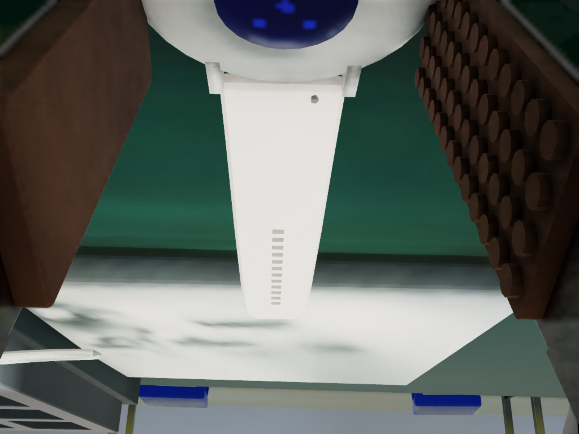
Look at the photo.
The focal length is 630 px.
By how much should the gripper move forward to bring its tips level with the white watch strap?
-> 1.6 cm
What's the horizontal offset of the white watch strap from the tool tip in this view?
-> left by 0.4 cm
